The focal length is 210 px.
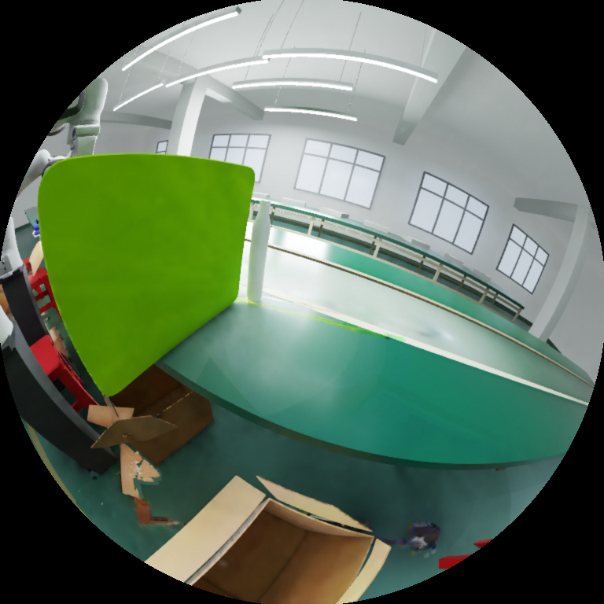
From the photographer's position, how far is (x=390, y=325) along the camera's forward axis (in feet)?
2.051

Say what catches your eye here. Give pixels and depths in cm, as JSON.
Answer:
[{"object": "brown carton", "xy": [307, 537], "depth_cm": 44.2}, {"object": "lime green board", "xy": [167, 213], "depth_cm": 23.0}]

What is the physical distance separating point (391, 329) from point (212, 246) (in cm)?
54.1

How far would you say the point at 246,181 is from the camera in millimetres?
362

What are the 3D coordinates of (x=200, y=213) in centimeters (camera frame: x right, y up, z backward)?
(-16.4, 14.3, -29.2)

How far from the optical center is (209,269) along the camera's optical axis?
14.73 inches

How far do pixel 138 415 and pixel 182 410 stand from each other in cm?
42.3

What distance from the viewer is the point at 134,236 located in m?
0.193

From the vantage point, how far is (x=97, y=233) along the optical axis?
14.1 centimetres

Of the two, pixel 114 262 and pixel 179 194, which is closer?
pixel 114 262

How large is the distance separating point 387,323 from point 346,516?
55.2cm

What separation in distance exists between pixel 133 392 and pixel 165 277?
83.3 centimetres

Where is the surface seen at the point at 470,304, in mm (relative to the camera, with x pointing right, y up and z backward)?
(1124, -18, -1083)

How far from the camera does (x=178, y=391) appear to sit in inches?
36.96

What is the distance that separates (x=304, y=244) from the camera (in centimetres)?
116.1

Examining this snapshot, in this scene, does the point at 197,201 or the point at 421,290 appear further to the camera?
the point at 421,290

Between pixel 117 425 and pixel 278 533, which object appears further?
pixel 278 533

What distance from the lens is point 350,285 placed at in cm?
83.2
